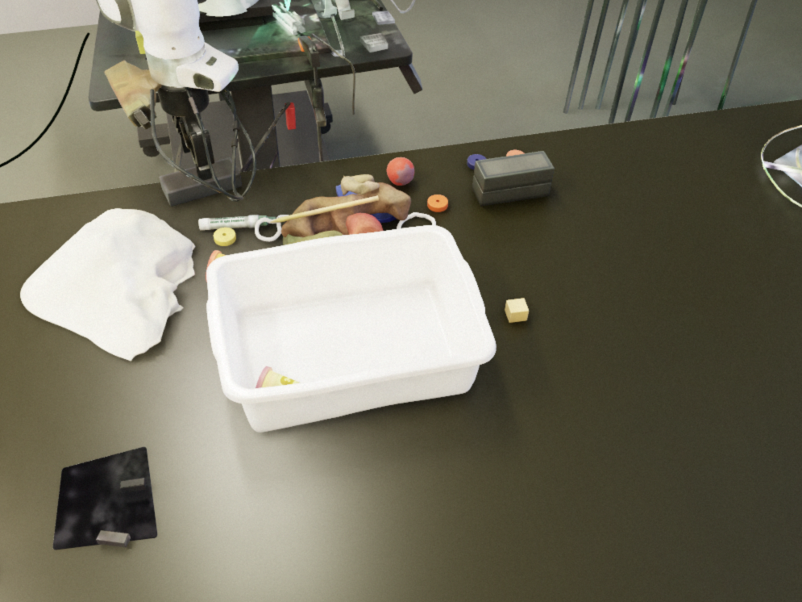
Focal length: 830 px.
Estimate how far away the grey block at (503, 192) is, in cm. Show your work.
Physical size: about 12.5 cm
Opposite edges: (473, 190), (544, 196)
Apparent size = sqrt((544 - 473)^2 + (196 - 190)^2) = 71 px
Distance from the camera = focal length * physical size / apparent size = 830 * 12.5 / 71 = 146.1 cm
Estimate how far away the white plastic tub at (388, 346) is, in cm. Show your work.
Physical size: about 36.8 cm
Opposite edges: (212, 350), (481, 297)
Apparent size = sqrt((481 - 212)^2 + (350 - 297)^2) = 274 px
Distance from the camera = focal length * physical size / apparent size = 830 * 36.8 / 274 = 111.5 cm
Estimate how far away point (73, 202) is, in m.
1.406
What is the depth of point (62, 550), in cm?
99.9
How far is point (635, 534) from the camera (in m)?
1.037
